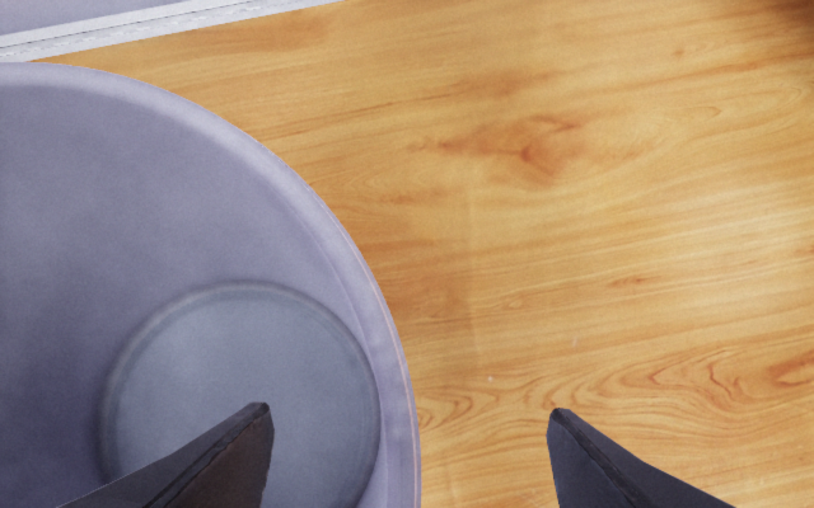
Give me the side offset to the spot at x=593, y=178, measured from the fingertips. Round it. Tell me briefly. -> It comes to 0.13 meters to the right.
Relative to my fingertips, how far to the side is the spot at x=813, y=305? Round it. Tell me briefly. -> 0.28 meters to the right to line up with the spot at x=813, y=305.
Is the spot at x=501, y=374 left or right of the robot hand? Tell me briefly. -> Right, that's it.
Find the depth of the spot at x=813, y=305. Round it. Tell me briefly. -> It's 0.44 meters away.
